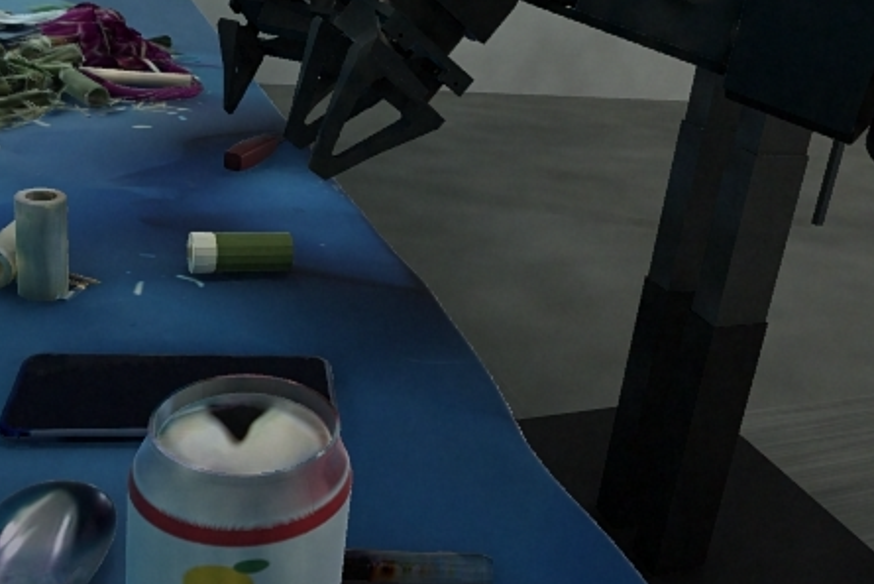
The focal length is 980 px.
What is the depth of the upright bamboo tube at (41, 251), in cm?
57.8
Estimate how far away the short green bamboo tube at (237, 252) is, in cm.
62.8
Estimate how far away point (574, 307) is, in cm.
254.1
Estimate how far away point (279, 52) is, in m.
0.902
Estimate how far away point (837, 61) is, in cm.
50.8
